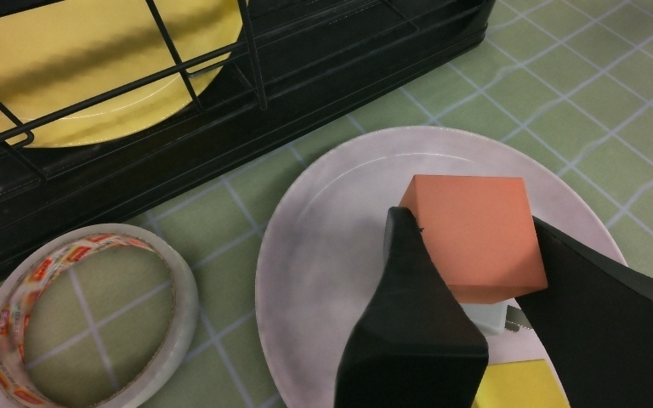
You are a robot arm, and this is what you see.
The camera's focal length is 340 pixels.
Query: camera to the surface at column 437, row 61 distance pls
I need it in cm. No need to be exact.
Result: Around 25 centimetres.
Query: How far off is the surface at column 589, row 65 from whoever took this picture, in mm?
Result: I'd say 263 millimetres.
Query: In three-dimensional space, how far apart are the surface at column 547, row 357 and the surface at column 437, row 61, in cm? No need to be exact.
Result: Just about 20 centimetres.
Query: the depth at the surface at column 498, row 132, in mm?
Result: I'd say 232 millimetres.
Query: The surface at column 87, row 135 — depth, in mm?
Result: Roughly 198 millimetres.
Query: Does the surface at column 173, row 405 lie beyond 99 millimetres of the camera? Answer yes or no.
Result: Yes
